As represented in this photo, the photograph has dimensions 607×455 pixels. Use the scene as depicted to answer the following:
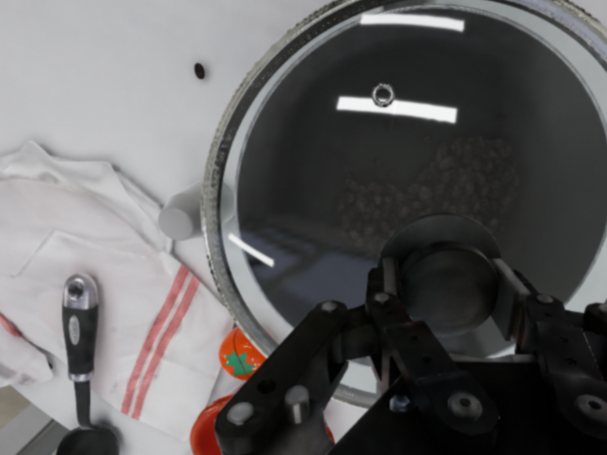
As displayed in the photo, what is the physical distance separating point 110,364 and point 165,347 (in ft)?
0.255

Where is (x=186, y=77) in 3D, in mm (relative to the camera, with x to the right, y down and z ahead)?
(-90, -121, 326)

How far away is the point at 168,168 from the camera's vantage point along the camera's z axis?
14.06 inches

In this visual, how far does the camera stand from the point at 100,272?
15.88 inches

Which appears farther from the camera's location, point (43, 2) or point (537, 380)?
point (43, 2)

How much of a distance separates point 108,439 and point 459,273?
57.1 centimetres

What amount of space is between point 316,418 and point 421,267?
0.075 meters

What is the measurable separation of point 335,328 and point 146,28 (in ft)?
1.022

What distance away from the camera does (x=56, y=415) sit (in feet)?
1.677

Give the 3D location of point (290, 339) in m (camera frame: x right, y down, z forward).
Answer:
(-0.002, 0.034, 0.102)

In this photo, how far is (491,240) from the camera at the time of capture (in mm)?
144

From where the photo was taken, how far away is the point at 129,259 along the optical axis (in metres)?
0.391

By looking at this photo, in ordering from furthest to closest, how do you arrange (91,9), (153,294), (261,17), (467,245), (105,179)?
1. (153,294)
2. (105,179)
3. (91,9)
4. (261,17)
5. (467,245)

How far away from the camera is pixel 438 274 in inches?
5.08

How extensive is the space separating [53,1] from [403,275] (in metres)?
0.354

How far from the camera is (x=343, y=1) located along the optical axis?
0.494 ft

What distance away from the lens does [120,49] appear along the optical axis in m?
0.330

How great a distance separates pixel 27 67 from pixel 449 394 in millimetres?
415

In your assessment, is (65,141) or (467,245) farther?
(65,141)

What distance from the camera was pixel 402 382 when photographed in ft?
0.266

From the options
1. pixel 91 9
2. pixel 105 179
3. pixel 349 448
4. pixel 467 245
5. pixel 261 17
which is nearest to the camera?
pixel 349 448

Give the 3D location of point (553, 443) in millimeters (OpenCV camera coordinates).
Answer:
(52, 45, 59)
